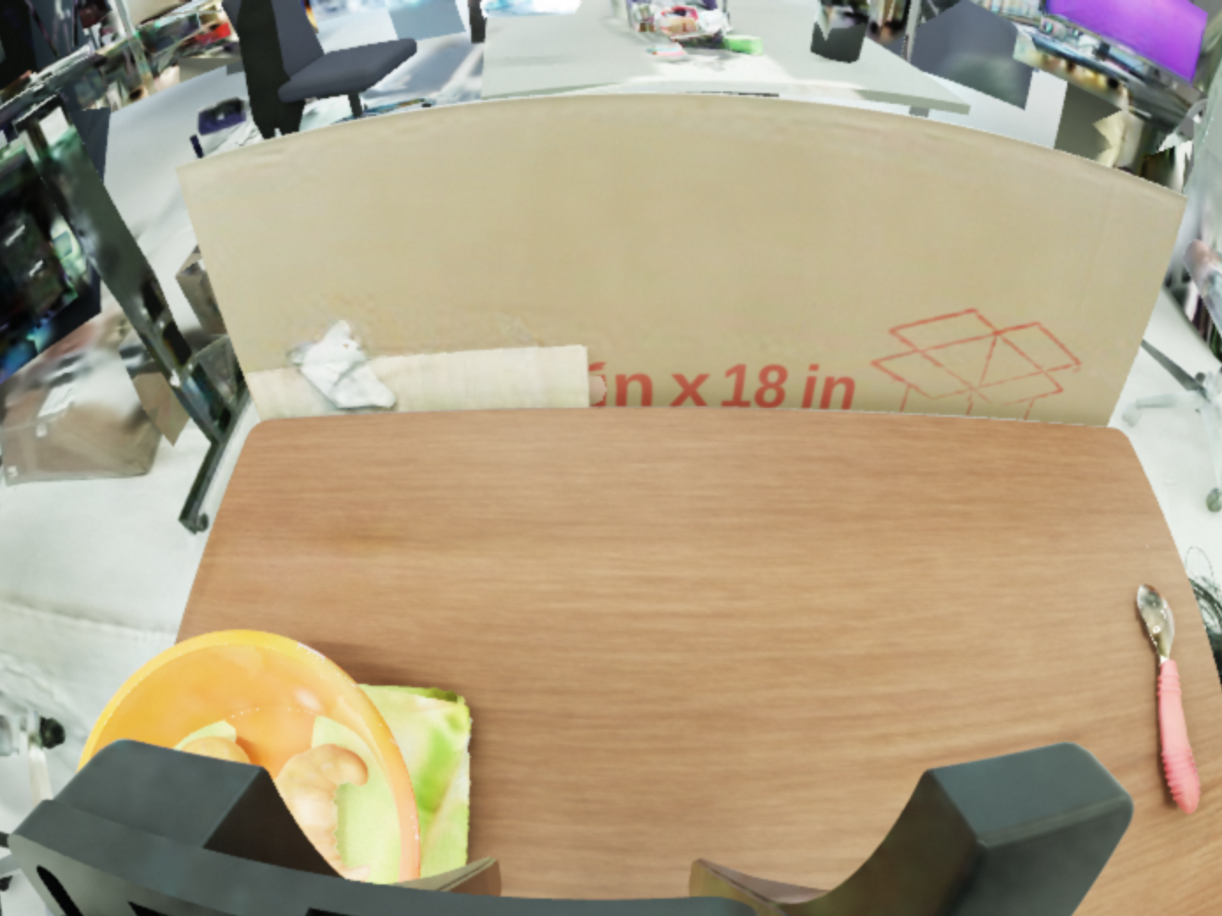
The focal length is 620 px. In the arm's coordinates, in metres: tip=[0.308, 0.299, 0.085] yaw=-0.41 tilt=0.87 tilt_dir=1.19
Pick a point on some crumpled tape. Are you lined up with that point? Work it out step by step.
Crumpled tape: at (364, 391)
Spot straight below the gripper: (603, 871)
Offset right in the picture ≈ -0.142 m
Offset up in the picture ≈ 0.250 m
Picture right, in the arm's axes = (cos(yaw), sin(yaw)) = (cos(-0.41), sin(-0.41)) = (0.917, -0.399)
Picture up, in the arm's axes = (-sin(yaw), cos(yaw)) = (0.399, 0.917)
Move = offset right × picture right + offset up × picture up = -0.142 × (0.917, -0.399) + 0.250 × (0.399, 0.917) = (-0.030, 0.286) m
Goal = tip + move = (0.308, 0.299) + (-0.030, 0.286) = (0.278, 0.585) m
Distance to move = √((-0.030)² + 0.286²) = 0.288 m
Lined up (within 0.02 m)? 0.288 ≥ 0.02, so no
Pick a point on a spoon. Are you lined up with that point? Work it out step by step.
Spoon: at (1173, 716)
Spot straight below the gripper: (603, 871)
Offset right in the picture ≈ 0.301 m
Offset up in the picture ≈ 0.026 m
Picture right, in the arm's axes = (cos(yaw), sin(yaw)) = (cos(-0.41), sin(-0.41)) = (0.917, -0.399)
Picture up, in the arm's axes = (-sin(yaw), cos(yaw)) = (0.399, 0.917)
Move = offset right × picture right + offset up × picture up = 0.301 × (0.917, -0.399) + 0.026 × (0.399, 0.917) = (0.286, -0.096) m
Goal = tip + move = (0.308, 0.299) + (0.286, -0.096) = (0.594, 0.203) m
Distance to move = √(0.286² + (-0.096)²) = 0.302 m
Lined up (within 0.02 m)? 0.302 ≥ 0.02, so no
